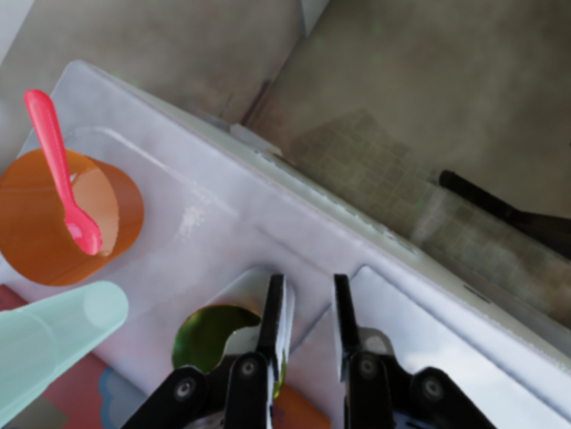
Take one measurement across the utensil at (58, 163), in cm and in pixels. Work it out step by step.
Actual span: about 15.8 cm
Opposite edges: (32, 90), (92, 254)
Span in the image = sqrt((92 - 32)^2 + (254 - 90)^2) = 175 px
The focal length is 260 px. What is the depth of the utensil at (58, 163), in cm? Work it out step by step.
Distance = focal length * actual span / span in the image = 260 * 15.8 / 175 = 23.5 cm
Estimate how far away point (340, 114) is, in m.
1.149
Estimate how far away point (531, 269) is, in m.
1.096
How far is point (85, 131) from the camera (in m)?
0.266
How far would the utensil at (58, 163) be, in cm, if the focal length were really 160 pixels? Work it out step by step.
Distance = focal length * actual span / span in the image = 160 * 15.8 / 175 = 14.4 cm
